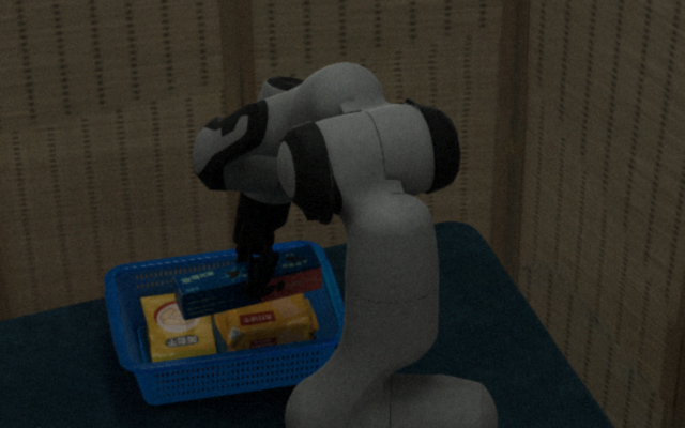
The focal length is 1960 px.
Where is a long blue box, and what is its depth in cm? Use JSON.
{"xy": [289, 281], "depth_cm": 289.3}
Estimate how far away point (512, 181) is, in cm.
381.8
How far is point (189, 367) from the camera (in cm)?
289.9
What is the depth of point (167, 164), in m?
3.709
